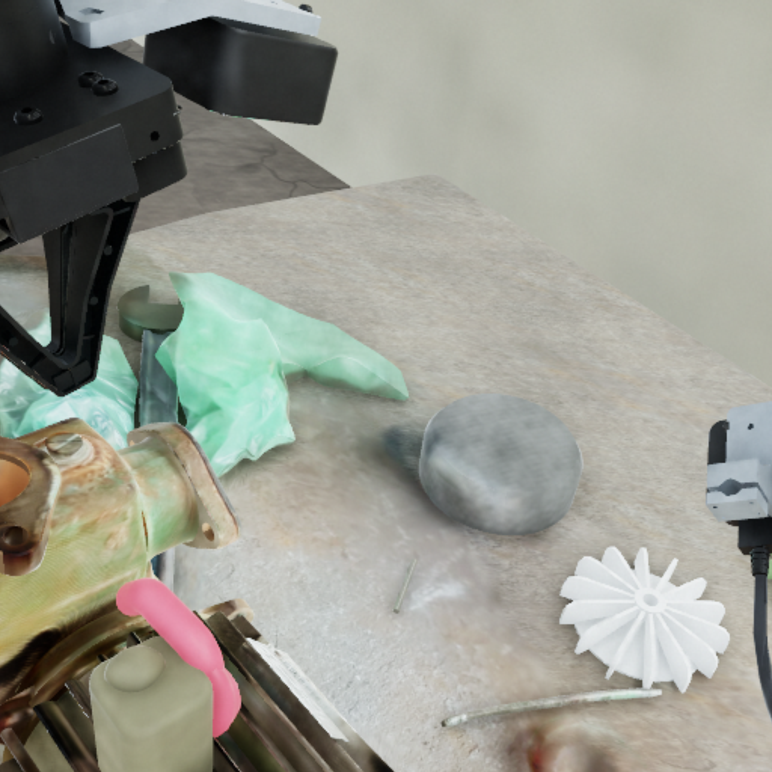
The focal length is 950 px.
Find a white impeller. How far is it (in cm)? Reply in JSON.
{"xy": [624, 606], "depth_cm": 57.8}
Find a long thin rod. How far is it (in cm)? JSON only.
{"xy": [545, 701], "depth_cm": 52.8}
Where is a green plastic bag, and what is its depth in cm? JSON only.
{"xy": [243, 376], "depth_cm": 63.6}
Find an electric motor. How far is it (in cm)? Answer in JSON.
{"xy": [139, 704], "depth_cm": 29.9}
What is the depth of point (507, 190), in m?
2.120
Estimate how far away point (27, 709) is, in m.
0.354
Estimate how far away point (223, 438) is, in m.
0.622
